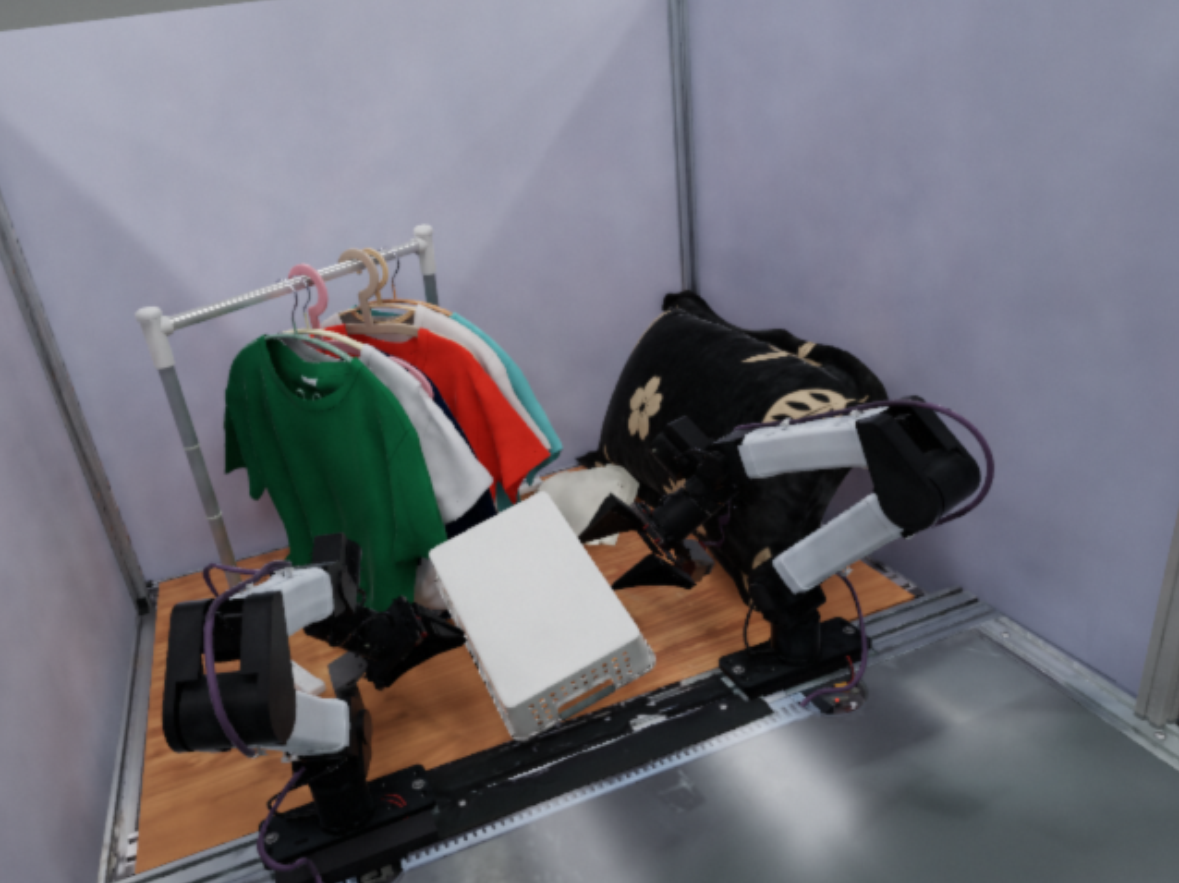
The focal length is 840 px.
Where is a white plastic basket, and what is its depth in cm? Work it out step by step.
Position in the image: (514, 588)
Opposite edges: (486, 519), (589, 707)
Span in the image = √((589 − 486)² + (707 − 519)²) = 214 px
True span ≈ 29.1 cm
Distance = focal length × true span ÷ span in the image = 840 × 29.1 ÷ 214 = 114.2 cm
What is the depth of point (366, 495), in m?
1.257
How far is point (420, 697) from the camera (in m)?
1.187
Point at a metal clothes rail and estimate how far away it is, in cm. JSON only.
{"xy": [156, 329], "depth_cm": 109.7}
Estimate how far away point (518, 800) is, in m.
0.989
